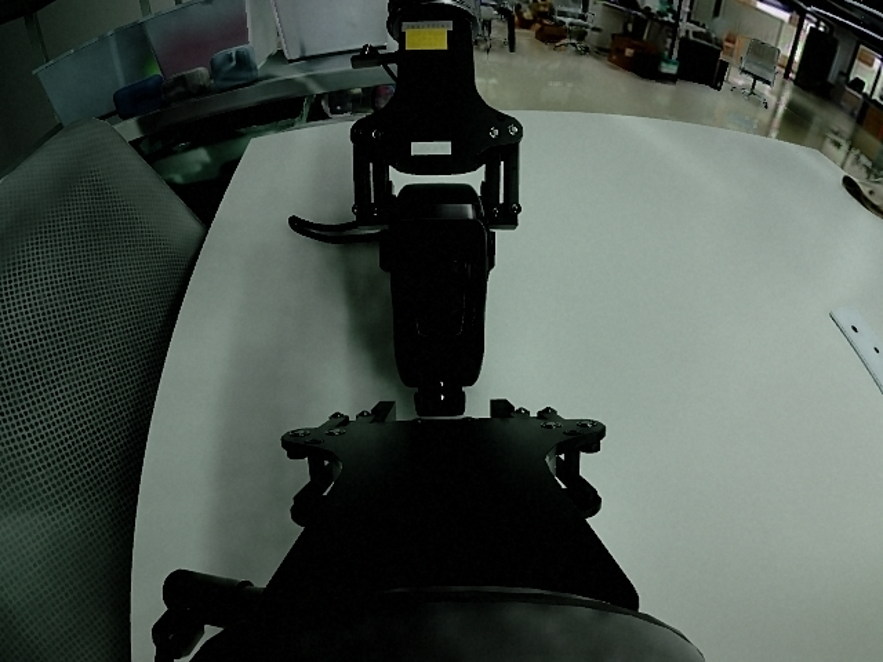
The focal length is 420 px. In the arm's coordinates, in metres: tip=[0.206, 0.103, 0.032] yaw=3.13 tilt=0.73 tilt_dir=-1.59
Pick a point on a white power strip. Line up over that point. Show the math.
White power strip: pixel (845, 322)
Spot straight below the gripper: (443, 456)
Error right in the picture ≈ 0.392 m
Error up in the picture ≈ 0.094 m
Picture right, in the arm's axes = (cos(yaw), sin(yaw)) = (cos(3.13), sin(3.13)) = (-1.000, 0.012)
Picture up, in the arm's axes = (-sin(yaw), cos(yaw)) = (-0.012, -1.000)
Move = error right × picture right + error up × picture up = 0.392 × (-1.000, 0.012) + 0.094 × (-0.012, -1.000) = (-0.393, -0.089) m
Target = tip + move = (0.206, 0.103) + (-0.393, -0.089) = (-0.187, 0.014) m
Distance to move = √((-0.393)² + (-0.089)²) = 0.403 m
Lined up to begin with (within 0.02 m)? 0.403 ≥ 0.02, so no
